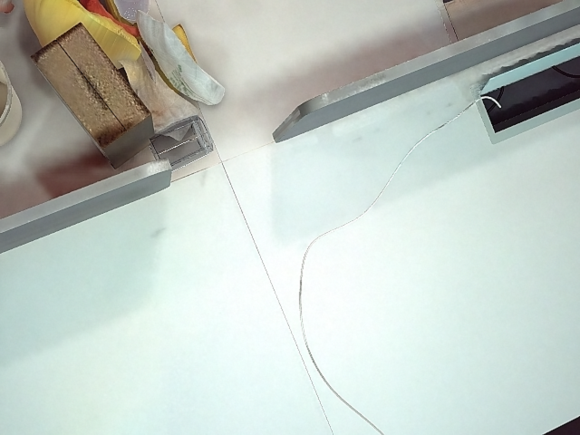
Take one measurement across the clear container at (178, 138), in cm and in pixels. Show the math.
Real size ≈ 7.6 cm
Edges: (171, 123), (190, 163)
Apparent size = √((190 - 171)² + (163 - 123)²) = 44 px
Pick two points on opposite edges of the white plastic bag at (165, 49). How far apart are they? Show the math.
Real size ≈ 19.8 cm
Edges: (135, 16), (214, 104)
Apparent size = √((214 - 135)² + (104 - 16)²) = 118 px
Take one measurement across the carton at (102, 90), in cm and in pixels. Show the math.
Real size ≈ 9.1 cm
Edges: (72, 114), (122, 75)
Apparent size = √((122 - 72)² + (114 - 75)²) = 63 px
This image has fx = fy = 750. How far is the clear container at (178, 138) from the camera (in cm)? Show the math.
Depth = focal length · real size / apparent size = 750 · 7.6 / 44 = 129.5 cm
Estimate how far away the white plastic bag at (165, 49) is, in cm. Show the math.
Depth = focal length · real size / apparent size = 750 · 19.8 / 118 = 125.8 cm
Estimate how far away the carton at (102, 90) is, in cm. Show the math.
Depth = focal length · real size / apparent size = 750 · 9.1 / 63 = 108.3 cm
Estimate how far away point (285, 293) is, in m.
1.379
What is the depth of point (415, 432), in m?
1.412
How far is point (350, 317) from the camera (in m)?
1.398
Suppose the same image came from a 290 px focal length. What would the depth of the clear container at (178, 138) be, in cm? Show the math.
Depth = focal length · real size / apparent size = 290 · 7.6 / 44 = 50.1 cm
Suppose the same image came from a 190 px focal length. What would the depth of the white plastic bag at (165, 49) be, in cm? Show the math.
Depth = focal length · real size / apparent size = 190 · 19.8 / 118 = 31.9 cm
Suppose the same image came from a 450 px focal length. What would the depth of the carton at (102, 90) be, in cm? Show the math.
Depth = focal length · real size / apparent size = 450 · 9.1 / 63 = 65.0 cm
